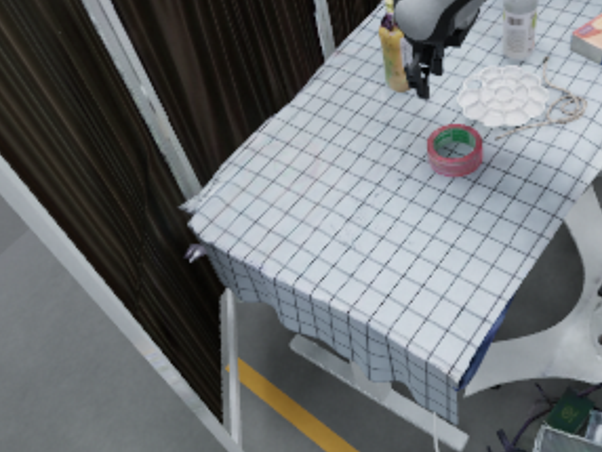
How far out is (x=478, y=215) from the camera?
1175 millimetres

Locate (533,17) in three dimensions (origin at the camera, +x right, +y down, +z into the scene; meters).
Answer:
(0.470, -0.421, 1.293)

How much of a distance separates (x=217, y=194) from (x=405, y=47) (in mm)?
481

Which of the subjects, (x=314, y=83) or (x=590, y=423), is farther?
(x=590, y=423)

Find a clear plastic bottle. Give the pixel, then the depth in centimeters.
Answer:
[516,3], 126.6 centimeters

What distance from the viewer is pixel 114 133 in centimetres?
122.6

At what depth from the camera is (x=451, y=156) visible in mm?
1268

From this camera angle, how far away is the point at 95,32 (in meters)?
1.22

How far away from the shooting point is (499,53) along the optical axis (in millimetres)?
1410

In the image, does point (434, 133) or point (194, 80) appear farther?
point (194, 80)

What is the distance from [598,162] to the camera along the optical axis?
1.21 metres

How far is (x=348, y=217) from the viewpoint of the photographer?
1.23m

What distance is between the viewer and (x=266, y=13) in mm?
1489

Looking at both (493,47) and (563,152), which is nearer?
(563,152)

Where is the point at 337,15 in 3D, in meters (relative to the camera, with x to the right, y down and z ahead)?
(0.097, -0.558, 1.700)

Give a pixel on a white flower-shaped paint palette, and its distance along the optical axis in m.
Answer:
(504, 97), 1.330 m

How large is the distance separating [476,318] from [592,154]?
417 millimetres

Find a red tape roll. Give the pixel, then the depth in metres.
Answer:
(451,169), 1.218 metres

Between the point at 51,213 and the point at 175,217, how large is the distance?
27.13 inches

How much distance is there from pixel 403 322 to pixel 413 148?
38.3cm
